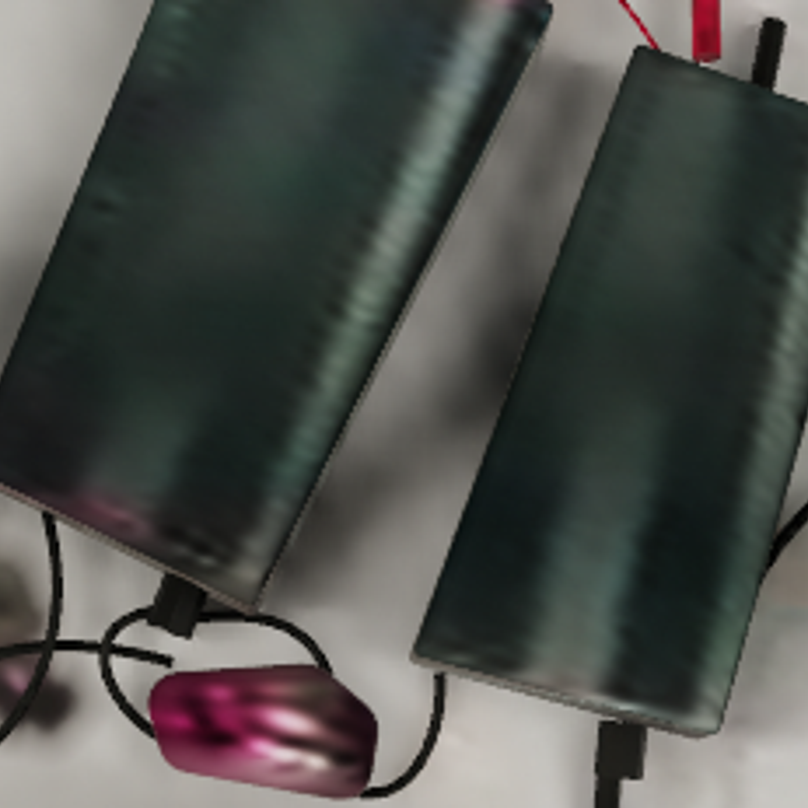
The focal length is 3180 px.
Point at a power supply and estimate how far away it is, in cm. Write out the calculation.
Position in the image: (690, 264)
Edge pixels: (561, 702), (779, 95)
Span in pixels = √((779 - 561)² + (702 - 95)²) = 645 px
Actual span ≈ 23.4 cm
Distance = focal length · actual span / span in pixels = 3180 · 23.4 / 645 = 115.4 cm
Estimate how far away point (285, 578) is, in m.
1.198
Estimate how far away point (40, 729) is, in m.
1.195
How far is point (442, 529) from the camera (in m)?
1.199
